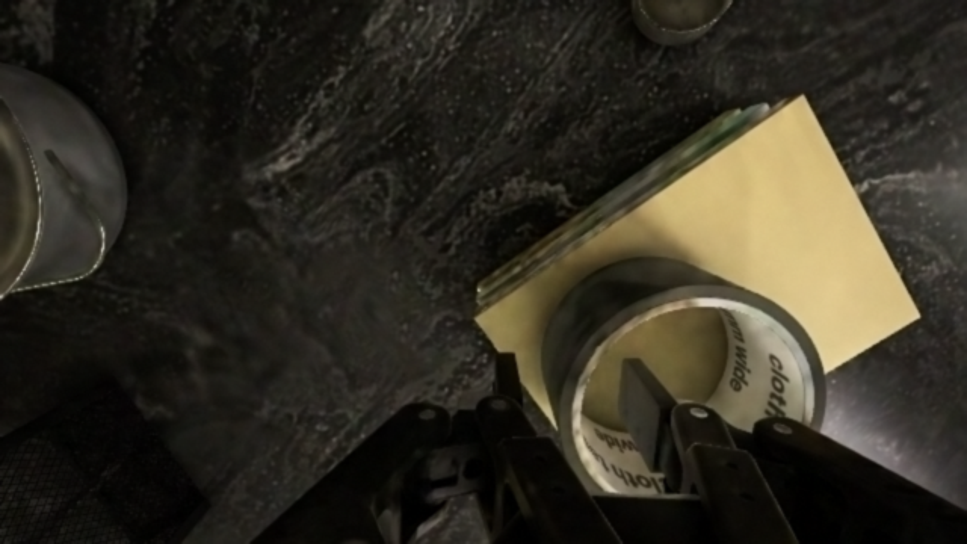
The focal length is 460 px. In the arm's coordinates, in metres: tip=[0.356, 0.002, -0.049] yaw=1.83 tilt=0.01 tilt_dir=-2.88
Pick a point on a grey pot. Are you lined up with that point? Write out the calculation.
Grey pot: at (67, 241)
Where the gripper would land: (553, 347)
Gap right in the picture ≈ -0.225 m
Gap up in the picture ≈ 0.033 m
Picture right, in the arm's axes = (cos(yaw), sin(yaw)) = (cos(1.83), sin(1.83)) = (-0.256, 0.967)
Picture up, in the arm's axes = (-sin(yaw), cos(yaw)) = (-0.967, -0.256)
Move = gap right · picture right + gap up · picture up = -0.225 · (-0.256, 0.967) + 0.033 · (-0.967, -0.256) = (0.026, -0.226) m
Target = tip + move = (0.356, 0.002) + (0.026, -0.226) = (0.382, -0.224) m
Length of the move = √(0.026² + (-0.226)²) = 0.227 m
Lined up (within 0.02 m)? 0.227 ≥ 0.02, so no
